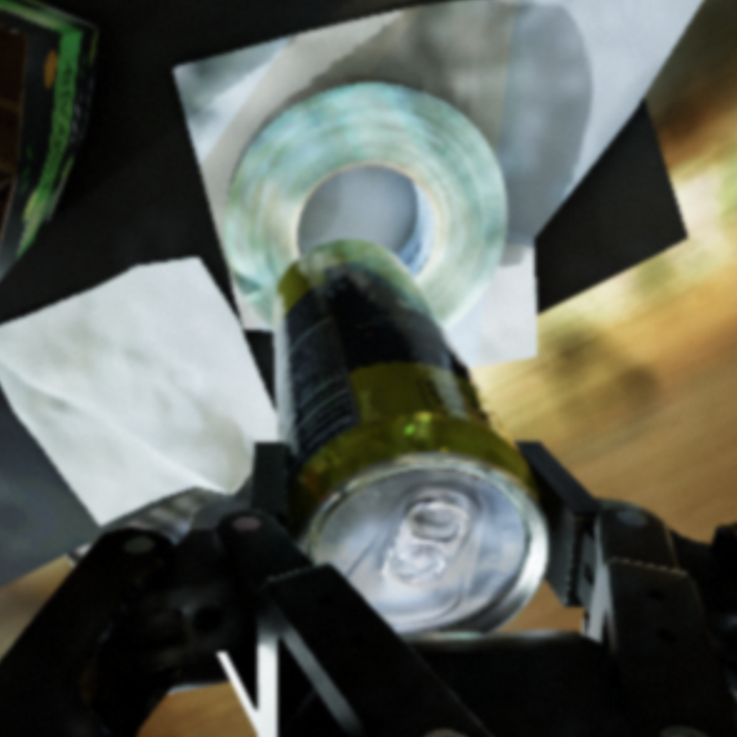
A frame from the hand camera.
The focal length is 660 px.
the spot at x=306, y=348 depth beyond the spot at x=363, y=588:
1.5 in
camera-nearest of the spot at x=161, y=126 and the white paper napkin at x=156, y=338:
The spot at x=161, y=126
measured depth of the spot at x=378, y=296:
7.8 in
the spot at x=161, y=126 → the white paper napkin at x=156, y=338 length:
5.2 in
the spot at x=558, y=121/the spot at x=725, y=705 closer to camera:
The spot at x=725, y=705
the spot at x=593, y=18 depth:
13.9 in
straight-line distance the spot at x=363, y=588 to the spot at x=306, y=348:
2.6 in
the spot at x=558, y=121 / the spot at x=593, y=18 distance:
2.1 in
